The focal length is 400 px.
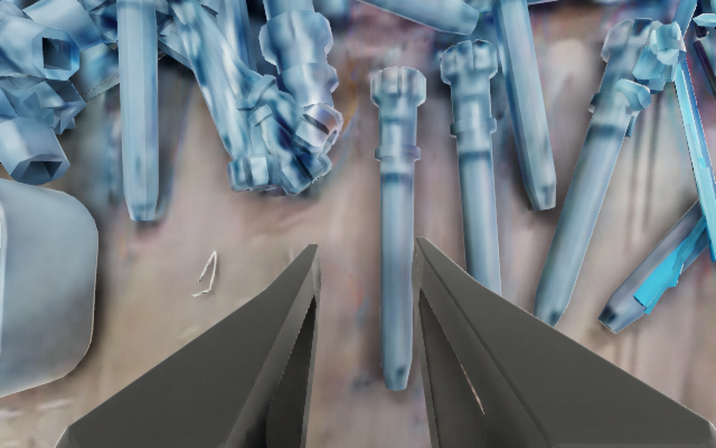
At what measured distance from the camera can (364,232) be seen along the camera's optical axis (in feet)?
0.45

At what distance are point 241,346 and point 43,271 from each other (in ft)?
0.28

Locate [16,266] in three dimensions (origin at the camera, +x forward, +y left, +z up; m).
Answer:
(0.102, 0.086, -0.011)

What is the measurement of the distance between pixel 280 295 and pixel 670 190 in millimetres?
136

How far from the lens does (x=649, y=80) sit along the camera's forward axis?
12.1cm

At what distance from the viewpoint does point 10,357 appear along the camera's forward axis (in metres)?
0.10

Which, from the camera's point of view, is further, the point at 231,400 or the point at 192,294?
the point at 192,294

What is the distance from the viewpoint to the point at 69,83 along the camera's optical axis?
0.426 feet

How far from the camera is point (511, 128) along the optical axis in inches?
5.47

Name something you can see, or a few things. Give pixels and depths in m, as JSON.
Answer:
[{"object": "blue-grey stem", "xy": [395, 267], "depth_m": 0.125}]

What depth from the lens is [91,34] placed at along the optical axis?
0.12 metres

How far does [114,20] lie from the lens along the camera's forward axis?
0.403 feet

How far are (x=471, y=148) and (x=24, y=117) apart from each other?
0.13 metres

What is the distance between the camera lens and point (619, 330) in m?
0.13

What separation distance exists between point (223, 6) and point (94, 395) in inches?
5.27

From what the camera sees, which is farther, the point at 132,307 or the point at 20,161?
the point at 132,307

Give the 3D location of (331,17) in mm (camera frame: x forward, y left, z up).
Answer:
(144, 9, 73)
